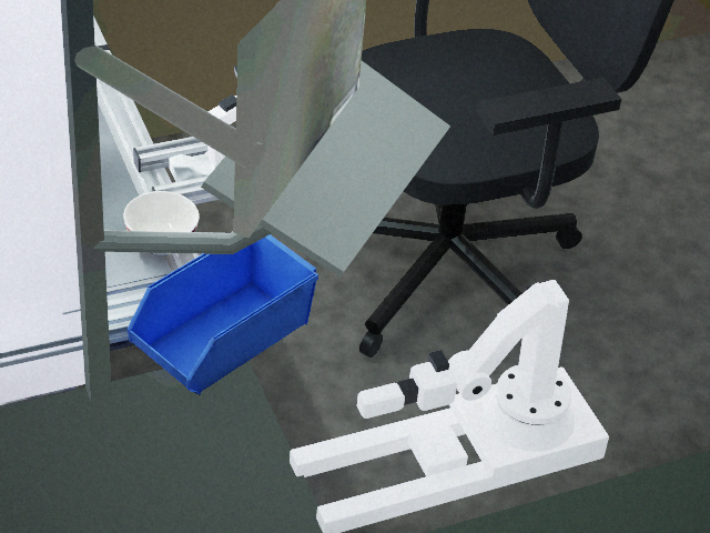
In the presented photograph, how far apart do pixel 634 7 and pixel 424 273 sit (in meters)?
0.746

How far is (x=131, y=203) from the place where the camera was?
2.451 metres

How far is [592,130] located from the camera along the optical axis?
321.7cm

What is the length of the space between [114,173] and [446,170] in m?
0.758

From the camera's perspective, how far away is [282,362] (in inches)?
131.85

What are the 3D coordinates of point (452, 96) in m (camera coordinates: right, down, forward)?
(0.198, -0.348, 3.267)

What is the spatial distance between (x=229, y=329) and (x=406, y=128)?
369 millimetres

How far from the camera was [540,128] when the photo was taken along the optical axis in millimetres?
3210

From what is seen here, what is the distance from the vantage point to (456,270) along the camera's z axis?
3594mm

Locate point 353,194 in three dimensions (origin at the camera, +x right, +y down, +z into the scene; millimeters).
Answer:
(-2, -92, 2061)

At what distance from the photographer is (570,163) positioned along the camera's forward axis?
3144 mm

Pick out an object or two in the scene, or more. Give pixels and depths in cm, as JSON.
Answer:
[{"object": "blue bin", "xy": [203, 333], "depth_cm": 233.7}]

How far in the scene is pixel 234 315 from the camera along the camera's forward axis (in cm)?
236.8

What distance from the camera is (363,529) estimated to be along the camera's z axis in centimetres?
304.7

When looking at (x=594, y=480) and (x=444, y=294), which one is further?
(x=444, y=294)

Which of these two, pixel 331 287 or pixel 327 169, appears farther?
pixel 331 287

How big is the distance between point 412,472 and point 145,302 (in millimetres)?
1049

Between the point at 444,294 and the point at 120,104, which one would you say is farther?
the point at 444,294
